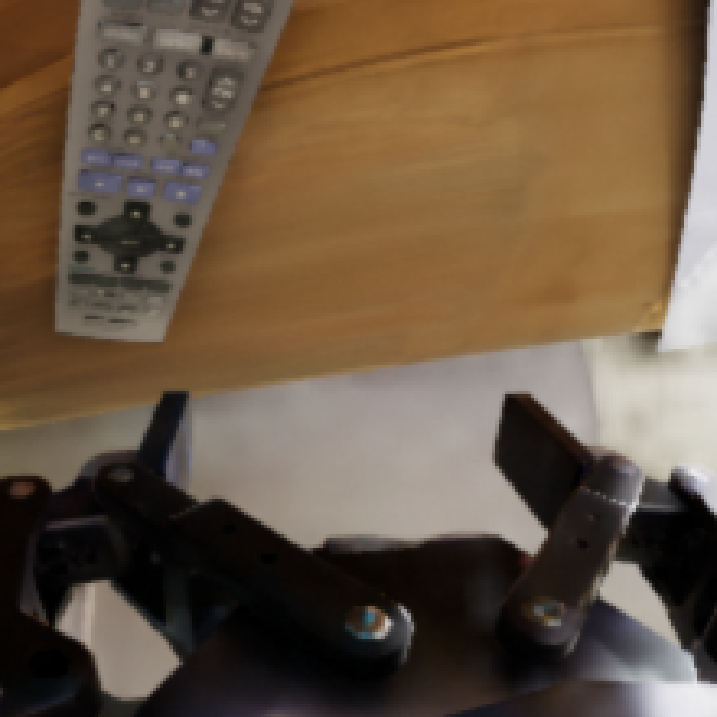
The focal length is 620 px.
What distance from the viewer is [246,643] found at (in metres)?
0.076

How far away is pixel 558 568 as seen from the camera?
0.087 m

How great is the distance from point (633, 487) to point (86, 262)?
0.192 meters

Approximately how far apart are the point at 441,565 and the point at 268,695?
3.8 centimetres

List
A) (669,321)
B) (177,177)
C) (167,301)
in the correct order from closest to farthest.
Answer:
1. (177,177)
2. (167,301)
3. (669,321)

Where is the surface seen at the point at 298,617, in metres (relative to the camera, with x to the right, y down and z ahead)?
(-0.007, 0.033, 0.074)

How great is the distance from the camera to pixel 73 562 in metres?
0.100

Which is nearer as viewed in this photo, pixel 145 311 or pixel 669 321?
pixel 145 311

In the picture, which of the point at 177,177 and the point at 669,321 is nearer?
the point at 177,177

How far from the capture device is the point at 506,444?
163 mm

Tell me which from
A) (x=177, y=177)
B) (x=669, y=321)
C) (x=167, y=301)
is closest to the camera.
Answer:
(x=177, y=177)

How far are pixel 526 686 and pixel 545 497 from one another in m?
0.075

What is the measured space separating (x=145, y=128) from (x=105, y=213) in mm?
41

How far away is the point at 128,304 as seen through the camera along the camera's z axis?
24.0cm

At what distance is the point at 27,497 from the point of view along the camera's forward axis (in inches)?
3.80

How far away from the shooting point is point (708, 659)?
0.085 metres

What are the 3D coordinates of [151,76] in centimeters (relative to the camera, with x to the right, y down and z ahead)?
(-5.1, -7.6, 14.6)

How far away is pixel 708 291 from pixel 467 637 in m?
0.275

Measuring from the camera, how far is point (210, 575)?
83 mm

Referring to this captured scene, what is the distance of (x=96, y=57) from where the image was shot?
0.136 m

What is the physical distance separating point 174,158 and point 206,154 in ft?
0.034

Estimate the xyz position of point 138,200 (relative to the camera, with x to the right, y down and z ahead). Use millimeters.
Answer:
(-69, -53, 187)
